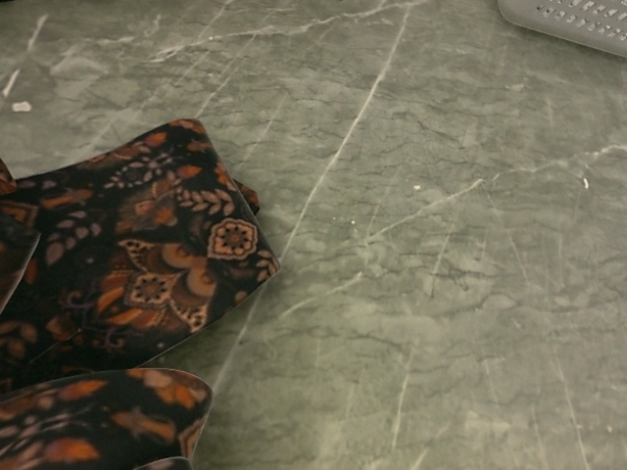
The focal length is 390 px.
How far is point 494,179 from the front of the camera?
242mm

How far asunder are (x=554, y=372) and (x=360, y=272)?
0.112 meters

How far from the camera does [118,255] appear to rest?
0.406 ft

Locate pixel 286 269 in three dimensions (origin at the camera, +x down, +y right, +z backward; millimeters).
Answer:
(16, -13, -183)

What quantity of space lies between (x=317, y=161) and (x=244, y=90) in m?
0.059

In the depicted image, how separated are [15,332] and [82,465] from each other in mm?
60

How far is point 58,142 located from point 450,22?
0.279 m

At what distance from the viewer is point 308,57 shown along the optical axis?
0.244 meters

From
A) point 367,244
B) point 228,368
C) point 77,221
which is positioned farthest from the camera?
point 367,244

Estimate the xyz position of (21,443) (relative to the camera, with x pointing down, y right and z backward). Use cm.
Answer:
(3.9, -5.5, -7.3)

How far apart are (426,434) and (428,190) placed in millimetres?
126

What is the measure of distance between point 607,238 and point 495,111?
10.9 cm

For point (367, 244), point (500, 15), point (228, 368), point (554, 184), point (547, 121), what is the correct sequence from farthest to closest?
point (500, 15), point (547, 121), point (554, 184), point (367, 244), point (228, 368)

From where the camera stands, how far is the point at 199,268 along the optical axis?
131 mm

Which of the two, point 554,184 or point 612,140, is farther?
point 612,140

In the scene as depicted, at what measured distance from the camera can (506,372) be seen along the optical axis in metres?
0.190

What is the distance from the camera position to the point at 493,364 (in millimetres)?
190

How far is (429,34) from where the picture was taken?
28.6 cm

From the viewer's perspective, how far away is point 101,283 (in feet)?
0.391

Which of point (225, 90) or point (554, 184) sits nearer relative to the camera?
point (225, 90)

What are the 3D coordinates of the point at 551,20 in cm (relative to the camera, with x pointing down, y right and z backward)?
(-16.8, 18.6, -30.5)

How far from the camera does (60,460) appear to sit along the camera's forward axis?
7.0 centimetres

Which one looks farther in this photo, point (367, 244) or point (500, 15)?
point (500, 15)
